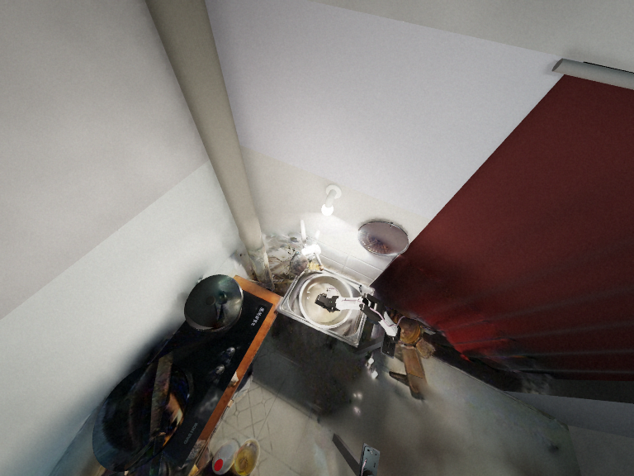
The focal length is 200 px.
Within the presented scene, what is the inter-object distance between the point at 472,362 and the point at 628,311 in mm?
1436

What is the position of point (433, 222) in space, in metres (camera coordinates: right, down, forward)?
(0.466, -0.061, 0.780)

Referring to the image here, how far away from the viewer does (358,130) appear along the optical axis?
0.654 meters

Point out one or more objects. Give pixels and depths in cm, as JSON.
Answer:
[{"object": "dark pot lid", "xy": [204, 307], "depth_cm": 92.4}, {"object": "white tap", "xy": [305, 249], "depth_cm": 107.0}, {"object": "black wok", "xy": [120, 447], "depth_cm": 76.3}]

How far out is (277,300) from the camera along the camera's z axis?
133.1 cm

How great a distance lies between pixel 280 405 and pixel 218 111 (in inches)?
77.58

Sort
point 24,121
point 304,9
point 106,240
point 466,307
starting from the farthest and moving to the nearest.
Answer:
point 466,307 → point 106,240 → point 304,9 → point 24,121

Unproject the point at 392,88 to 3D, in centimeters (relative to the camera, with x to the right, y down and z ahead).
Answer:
(20.6, -41.0, 53.4)

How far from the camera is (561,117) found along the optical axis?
435 mm

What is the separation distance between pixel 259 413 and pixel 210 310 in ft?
3.897

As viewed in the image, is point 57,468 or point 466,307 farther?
point 466,307

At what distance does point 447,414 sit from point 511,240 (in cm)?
178.3

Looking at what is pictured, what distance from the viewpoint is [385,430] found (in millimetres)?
1538

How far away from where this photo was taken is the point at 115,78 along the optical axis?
1.626ft

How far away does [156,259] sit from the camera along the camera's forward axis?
801 mm

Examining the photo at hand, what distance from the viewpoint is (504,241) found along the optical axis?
72.6 cm

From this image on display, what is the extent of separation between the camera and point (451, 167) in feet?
2.012

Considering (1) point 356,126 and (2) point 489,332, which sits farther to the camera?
(2) point 489,332
